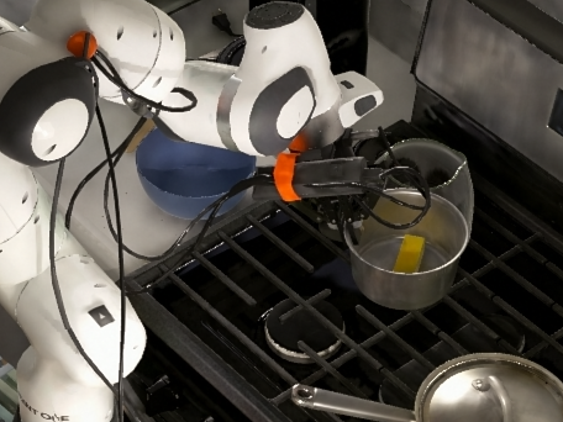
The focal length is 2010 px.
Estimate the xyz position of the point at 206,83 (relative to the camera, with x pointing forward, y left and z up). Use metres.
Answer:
(2.289, 0.085, 0.145)

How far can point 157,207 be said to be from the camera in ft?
9.333

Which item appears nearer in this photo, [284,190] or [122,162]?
[284,190]

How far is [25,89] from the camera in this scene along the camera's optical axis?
191.1 centimetres

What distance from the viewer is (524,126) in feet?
9.022

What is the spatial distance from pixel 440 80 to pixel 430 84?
22mm

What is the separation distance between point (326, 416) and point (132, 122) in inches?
25.68

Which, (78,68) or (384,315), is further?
(384,315)

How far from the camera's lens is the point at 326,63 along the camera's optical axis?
233.2 centimetres

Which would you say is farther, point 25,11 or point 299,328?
point 25,11

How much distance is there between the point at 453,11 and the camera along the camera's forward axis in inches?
109.59

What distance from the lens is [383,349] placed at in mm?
2698

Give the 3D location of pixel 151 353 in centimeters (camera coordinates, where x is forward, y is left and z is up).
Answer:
(265.8, 17.2, -18.8)

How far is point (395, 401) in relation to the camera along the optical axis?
8.501 ft

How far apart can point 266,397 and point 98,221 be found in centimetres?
39.3

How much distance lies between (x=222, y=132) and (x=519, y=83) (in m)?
0.606

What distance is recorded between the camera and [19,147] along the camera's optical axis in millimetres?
1920
